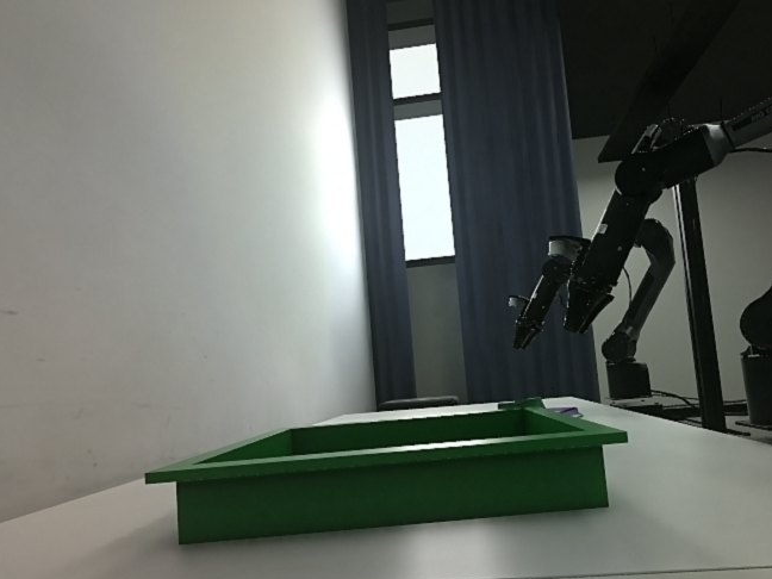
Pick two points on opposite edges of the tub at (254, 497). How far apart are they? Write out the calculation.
Physical size ≈ 31.6 cm
Opposite edges: (176, 491), (602, 453)
Size in pixels = √((602 - 176)² + (491 - 453)²) = 428 px
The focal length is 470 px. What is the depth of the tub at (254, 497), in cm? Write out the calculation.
Distance from the camera = focal length · physical size / size in pixels = 470 · 31.6 / 428 = 34.7 cm
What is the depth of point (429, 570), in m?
0.261
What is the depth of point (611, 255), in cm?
66.1
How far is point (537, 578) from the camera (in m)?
0.240
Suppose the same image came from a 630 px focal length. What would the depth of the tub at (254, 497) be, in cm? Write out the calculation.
Distance from the camera = focal length · physical size / size in pixels = 630 · 31.6 / 428 = 46.5 cm
